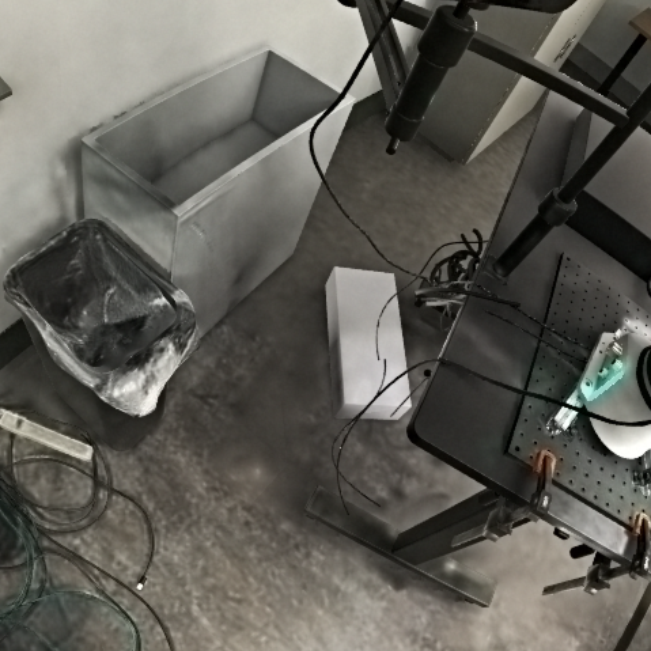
(1) Need the camera-distance difference: the point at (540, 585) minus the point at (158, 113).
Options: 0.21 m | 0.34 m | 0.13 m | 0.08 m
Solution: 0.34 m
(2) depth from camera for the waste bin at (106, 318)
Options: 1.21 m | 0.14 m | 0.29 m | 0.60 m
Solution: 1.21 m
(3) Need depth of the point at (93, 197) from the camera.
Options: 0.35 m | 0.64 m | 2.19 m | 1.18 m
Solution: 1.18 m
(4) Check whether the distance from the camera to the point at (560, 595) exceeds 0.76 m.
Options: Yes | No
Solution: Yes
(5) Is the point at (131, 432) less than 2.3 m from the camera?
Options: Yes | No
Solution: Yes
(6) Find the depth of the point at (518, 4).
Options: 0.16 m | 0.33 m | 0.07 m | 0.03 m
Solution: 0.33 m
(7) how far away is the waste bin at (106, 318) from the point at (131, 432)
Options: 1.57 m | 0.91 m | 0.52 m | 0.30 m
Solution: 0.30 m
